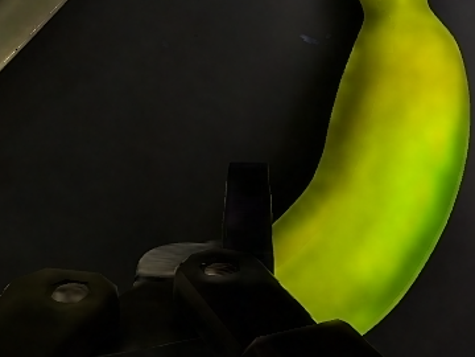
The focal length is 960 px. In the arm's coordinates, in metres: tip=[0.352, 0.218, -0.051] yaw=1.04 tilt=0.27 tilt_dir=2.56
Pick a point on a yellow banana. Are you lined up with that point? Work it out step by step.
Yellow banana: at (420, 155)
Spot straight below the gripper: (414, 200)
Gap right in the image ≈ 0.001 m
Gap up in the image ≈ 0.009 m
Image right, in the arm's axes = (cos(yaw), sin(yaw)) = (cos(1.04), sin(1.04)) = (0.506, 0.862)
Image up, in the arm's axes = (-sin(yaw), cos(yaw)) = (-0.862, 0.506)
Move = gap right × image right + gap up × image up = 0.001 × (0.506, 0.862) + 0.009 × (-0.862, 0.506) = (-0.007, 0.005) m
Goal = tip + move = (0.352, 0.218) + (-0.007, 0.005) = (0.345, 0.223) m
Length of the move = √((-0.007)² + 0.005²) = 0.009 m
Lined up (within 0.02 m)? 0.009 < 0.02, so yes
